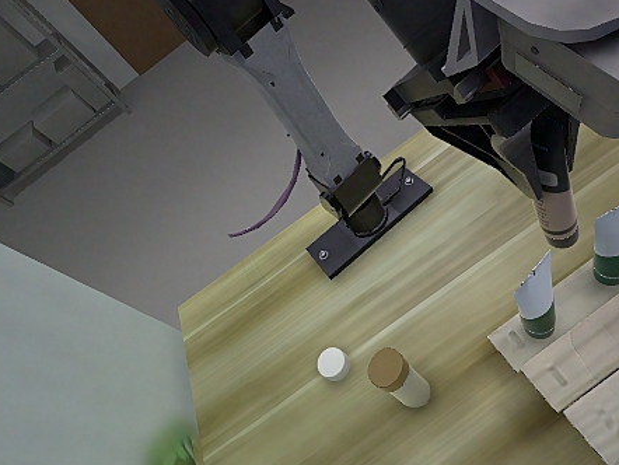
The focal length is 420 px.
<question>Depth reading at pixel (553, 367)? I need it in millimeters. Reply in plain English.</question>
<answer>I'd estimate 367mm.</answer>
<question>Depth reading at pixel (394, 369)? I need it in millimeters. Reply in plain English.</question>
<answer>I'd estimate 409mm.</answer>
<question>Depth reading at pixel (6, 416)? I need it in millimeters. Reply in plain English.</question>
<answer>I'd estimate 436mm.</answer>
